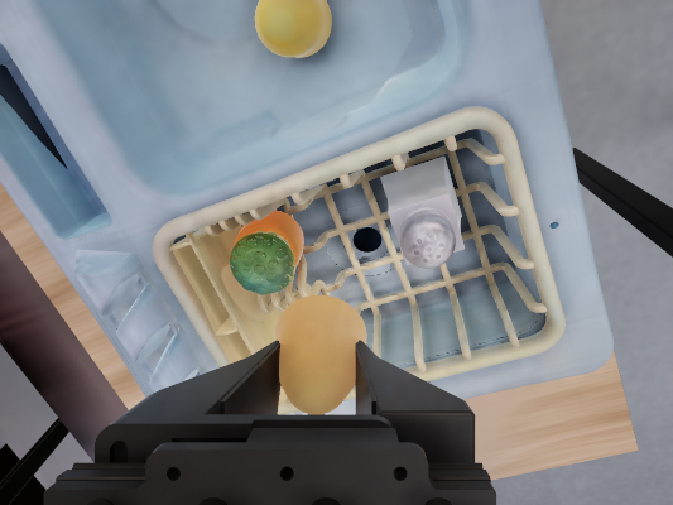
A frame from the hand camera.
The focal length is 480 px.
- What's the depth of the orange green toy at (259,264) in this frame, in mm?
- 236 mm
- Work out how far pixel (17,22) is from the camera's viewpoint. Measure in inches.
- 8.5 in
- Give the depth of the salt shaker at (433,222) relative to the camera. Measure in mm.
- 205 mm
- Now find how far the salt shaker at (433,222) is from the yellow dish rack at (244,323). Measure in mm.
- 122 mm
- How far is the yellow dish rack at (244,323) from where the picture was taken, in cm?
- 26.5 cm
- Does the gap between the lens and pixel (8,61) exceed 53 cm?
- no
